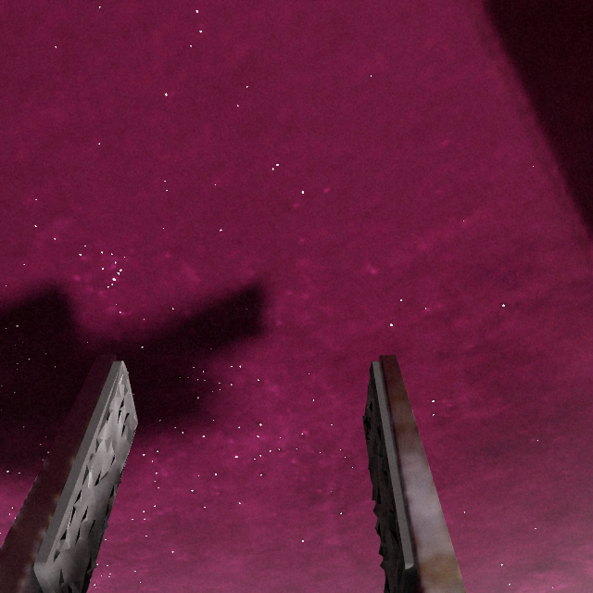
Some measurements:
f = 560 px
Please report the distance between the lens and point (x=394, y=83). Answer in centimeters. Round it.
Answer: approximately 15 cm
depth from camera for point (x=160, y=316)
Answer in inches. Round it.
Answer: approximately 8 in
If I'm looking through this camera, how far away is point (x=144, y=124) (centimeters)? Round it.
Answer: approximately 16 cm
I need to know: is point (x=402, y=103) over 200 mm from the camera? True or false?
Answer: false
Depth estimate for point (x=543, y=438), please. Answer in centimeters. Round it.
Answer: approximately 24 cm
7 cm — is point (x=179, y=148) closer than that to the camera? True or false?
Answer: false
